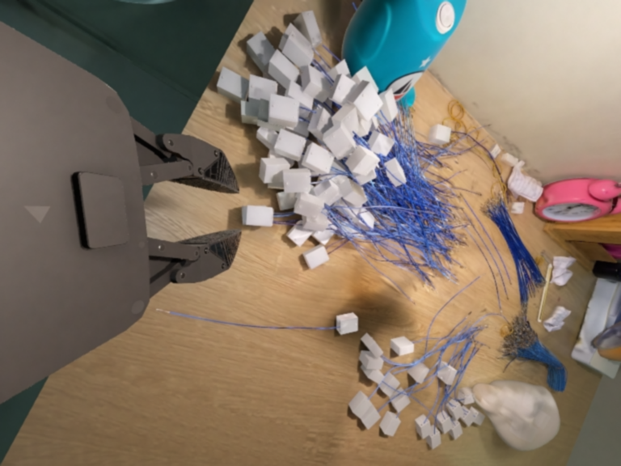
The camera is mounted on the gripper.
the white rectangular block @ (259, 214) depth (inches)	9.7
Image vertical correction to aim the fingers at pixel (226, 386)	down
pixel (191, 312) sideways correction (inches)	3.7 left
